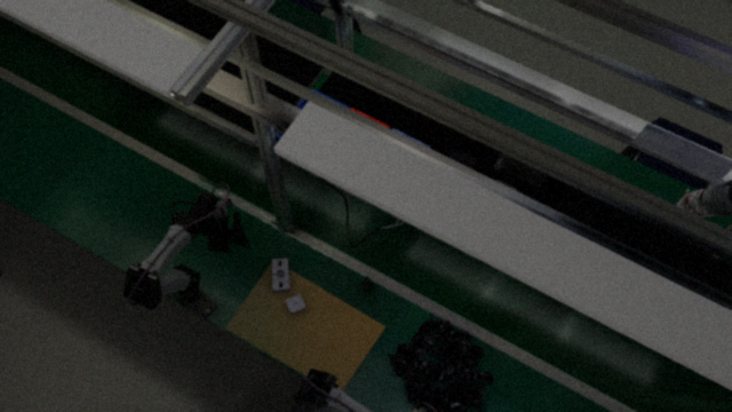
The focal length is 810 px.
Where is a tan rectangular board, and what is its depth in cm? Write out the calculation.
Position in the image: (301, 346)
Opposite edges: (249, 294), (362, 361)
Apparent size = √((362 − 249)² + (361 − 294)²) = 131 px
Actual size ≈ 44.2 cm
Depth = focal length × actual size ÷ apparent size = 810 × 44.2 ÷ 131 = 273.3 cm
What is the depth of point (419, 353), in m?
2.552
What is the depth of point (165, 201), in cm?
286.6
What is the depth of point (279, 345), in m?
2.622
